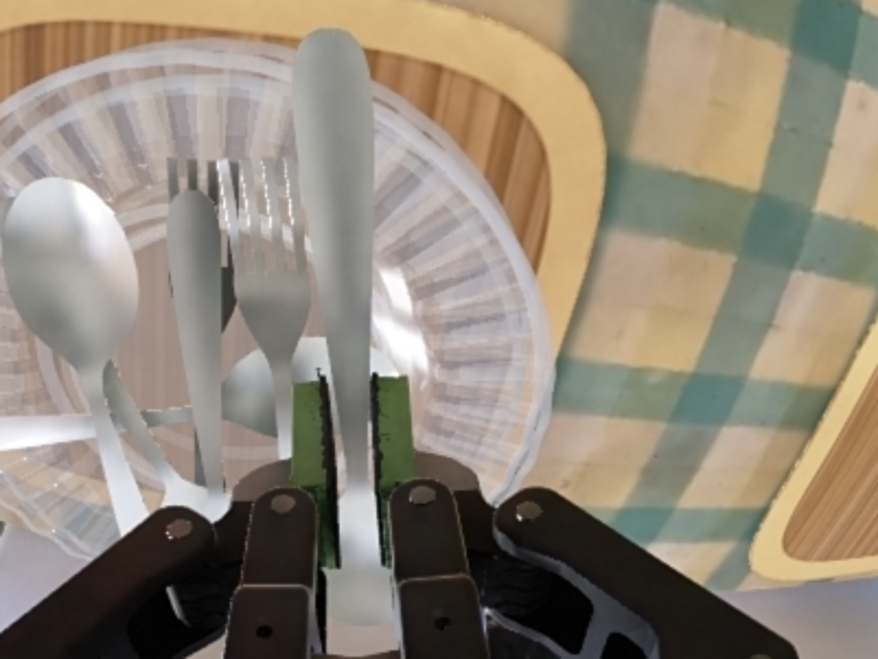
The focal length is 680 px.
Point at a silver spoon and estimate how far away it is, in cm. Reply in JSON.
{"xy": [71, 285], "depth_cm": 18.2}
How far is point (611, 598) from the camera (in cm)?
9.1
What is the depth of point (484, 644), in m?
0.082
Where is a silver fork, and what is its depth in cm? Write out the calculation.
Location: (259, 292)
Edge pixels: (241, 311), (310, 301)
Span in the image = √((310 - 241)² + (311 - 301)²) = 70 px
Real span ≈ 2.0 cm
Distance from the camera = focal length × real span / span in the image = 680 × 2.0 / 70 = 19.4 cm
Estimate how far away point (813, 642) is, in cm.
33.5
